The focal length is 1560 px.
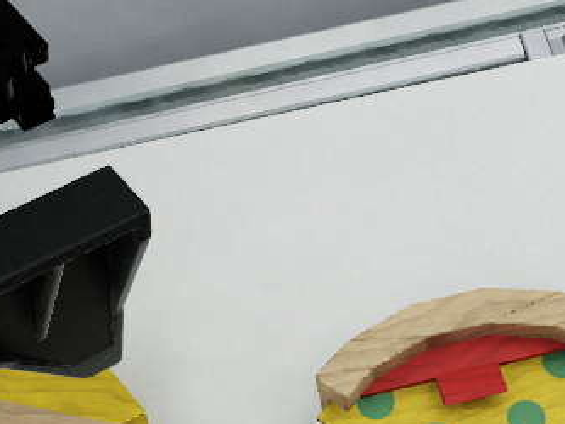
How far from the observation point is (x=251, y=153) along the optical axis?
1.915 ft

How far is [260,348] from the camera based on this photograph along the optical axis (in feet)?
1.779

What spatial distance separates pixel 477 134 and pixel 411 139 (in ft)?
0.081

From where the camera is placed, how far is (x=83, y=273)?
39.4cm

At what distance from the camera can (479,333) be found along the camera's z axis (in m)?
0.487

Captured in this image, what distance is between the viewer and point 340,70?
656mm

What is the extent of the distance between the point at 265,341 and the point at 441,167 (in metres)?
0.094

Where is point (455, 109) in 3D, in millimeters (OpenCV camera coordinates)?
(65, -39, 585)

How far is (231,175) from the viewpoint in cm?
58.0

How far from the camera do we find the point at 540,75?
1.932ft

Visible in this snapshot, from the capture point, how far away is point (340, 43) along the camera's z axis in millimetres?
649

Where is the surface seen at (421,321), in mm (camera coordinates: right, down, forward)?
(43, 34, 484)

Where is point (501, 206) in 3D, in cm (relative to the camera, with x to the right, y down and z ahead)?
(7.9, -0.2, 56.2)

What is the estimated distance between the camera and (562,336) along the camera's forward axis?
19.01 inches
